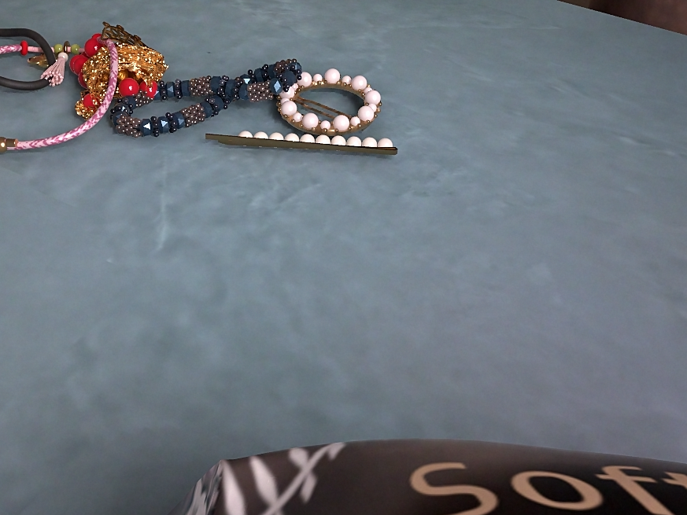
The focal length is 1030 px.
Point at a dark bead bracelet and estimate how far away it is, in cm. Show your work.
Position in the image: (260, 91)
Opposite edges: (114, 124), (298, 62)
Size in the image = sqrt((298 - 114)**2 + (124 - 62)**2) = 194 px
Physical size ~ 7.2 cm
Depth = focal length * physical size / size in the image = 1030 * 7.2 / 194 = 38.2 cm
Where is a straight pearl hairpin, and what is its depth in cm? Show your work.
Position in the image: (245, 140)
Opposite edges: (205, 136), (395, 147)
Size in the image = sqrt((395 - 205)**2 + (147 - 136)**2) = 190 px
Physical size ~ 6.8 cm
Depth = focal length * physical size / size in the image = 1030 * 6.8 / 190 = 36.9 cm
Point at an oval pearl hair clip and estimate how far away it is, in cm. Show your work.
Position in the image: (346, 128)
Opposite edges: (277, 102), (381, 102)
Size in the image = 381 - 277 = 104 px
Physical size ~ 3.9 cm
Depth = focal length * physical size / size in the image = 1030 * 3.9 / 104 = 38.6 cm
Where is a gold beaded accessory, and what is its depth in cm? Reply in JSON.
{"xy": [143, 73], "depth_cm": 38.3}
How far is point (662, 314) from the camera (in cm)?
30.9
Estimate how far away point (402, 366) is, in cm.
28.9
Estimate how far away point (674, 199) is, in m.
0.353
